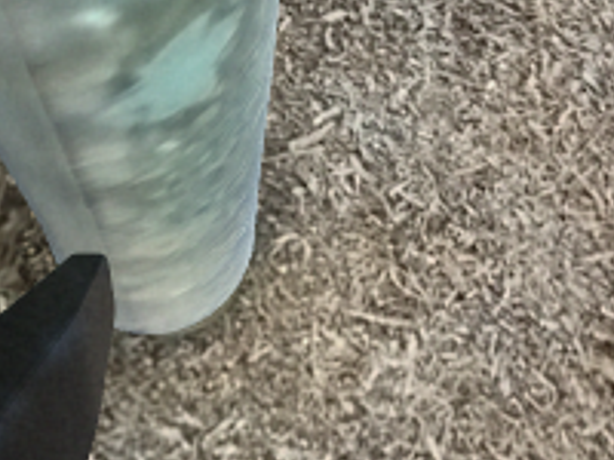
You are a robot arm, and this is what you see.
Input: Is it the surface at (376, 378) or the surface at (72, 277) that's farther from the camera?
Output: surface at (376, 378)
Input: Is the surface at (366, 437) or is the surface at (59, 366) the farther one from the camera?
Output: surface at (366, 437)
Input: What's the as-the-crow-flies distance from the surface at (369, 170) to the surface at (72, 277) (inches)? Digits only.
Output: 12.5
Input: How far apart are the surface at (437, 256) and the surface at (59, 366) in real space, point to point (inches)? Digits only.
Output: 12.9
